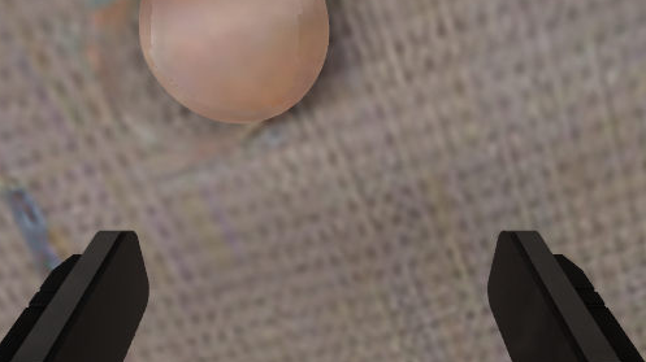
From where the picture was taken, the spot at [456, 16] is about 7.1in away.
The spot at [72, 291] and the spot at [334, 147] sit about 4.9in from each other.
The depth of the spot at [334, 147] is 7.8in.
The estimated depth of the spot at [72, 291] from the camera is 3.5in.
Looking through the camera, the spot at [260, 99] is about 6.1in away.
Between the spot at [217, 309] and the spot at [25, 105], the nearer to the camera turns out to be the spot at [25, 105].
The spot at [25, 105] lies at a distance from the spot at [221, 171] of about 3.2in.
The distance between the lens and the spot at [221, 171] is 8.0in.
